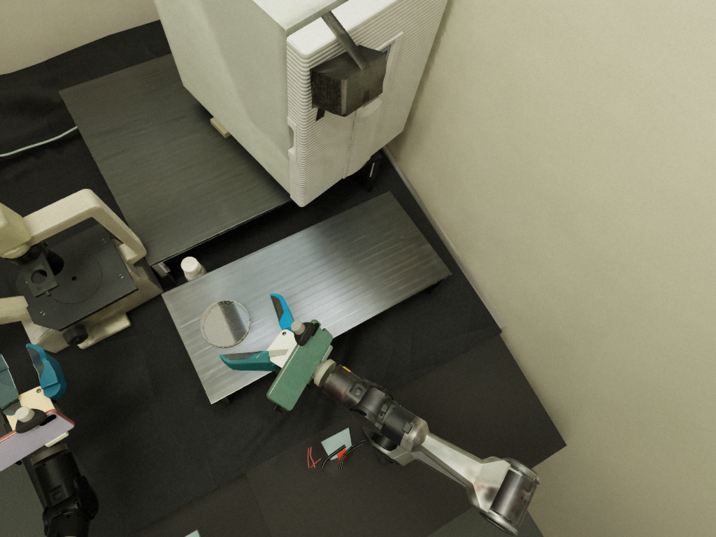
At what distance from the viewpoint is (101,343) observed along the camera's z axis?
3.469 ft

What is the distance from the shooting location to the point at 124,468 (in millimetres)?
974

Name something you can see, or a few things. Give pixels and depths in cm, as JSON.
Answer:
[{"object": "beige microscope", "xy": [91, 308], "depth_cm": 90.2}, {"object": "dark grey block", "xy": [327, 80], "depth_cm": 62.5}, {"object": "clear petri dish", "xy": [228, 325], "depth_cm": 93.4}]

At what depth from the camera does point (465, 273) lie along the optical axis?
1227mm

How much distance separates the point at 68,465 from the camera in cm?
75.7

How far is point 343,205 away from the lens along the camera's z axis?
1.255 meters

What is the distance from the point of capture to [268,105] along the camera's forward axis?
79.9cm

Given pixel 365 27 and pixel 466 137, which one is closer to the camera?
pixel 365 27

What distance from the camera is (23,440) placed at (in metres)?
0.712

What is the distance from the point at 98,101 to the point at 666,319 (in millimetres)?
1289

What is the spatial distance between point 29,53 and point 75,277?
798mm

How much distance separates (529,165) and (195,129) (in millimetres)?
776

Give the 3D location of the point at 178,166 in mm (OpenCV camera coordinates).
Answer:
(-422, -241, 1055)

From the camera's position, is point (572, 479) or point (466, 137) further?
point (572, 479)

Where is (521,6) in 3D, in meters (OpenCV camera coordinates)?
(0.256, -0.410, 0.701)

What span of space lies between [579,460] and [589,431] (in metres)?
0.161

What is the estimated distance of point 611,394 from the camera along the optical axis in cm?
94.5

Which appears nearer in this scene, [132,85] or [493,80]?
[493,80]
